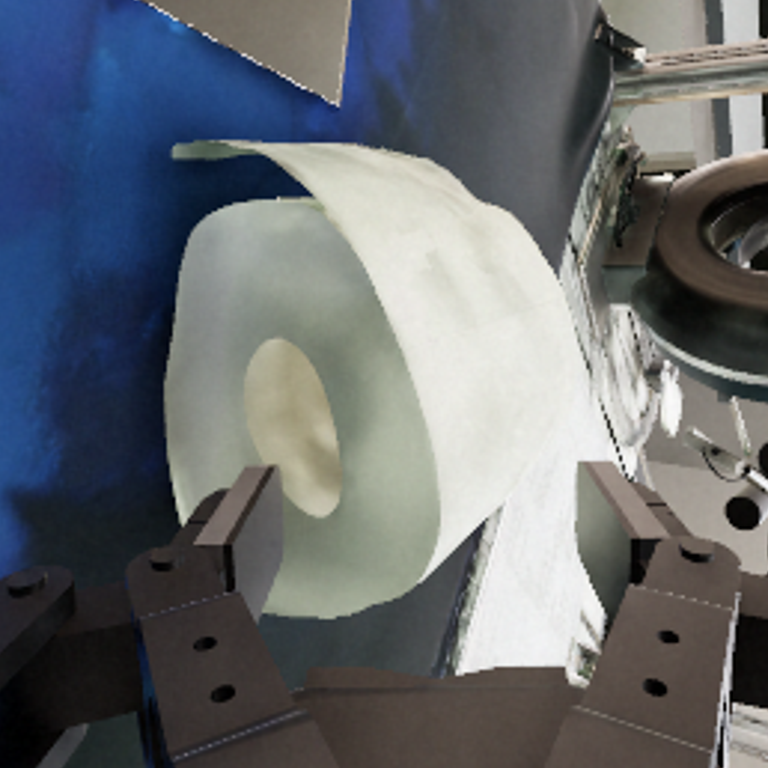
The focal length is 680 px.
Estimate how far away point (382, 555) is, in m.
0.17
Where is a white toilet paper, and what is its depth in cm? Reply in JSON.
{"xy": [299, 317], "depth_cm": 17.2}
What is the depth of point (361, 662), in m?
0.30
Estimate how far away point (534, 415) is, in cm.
21.0
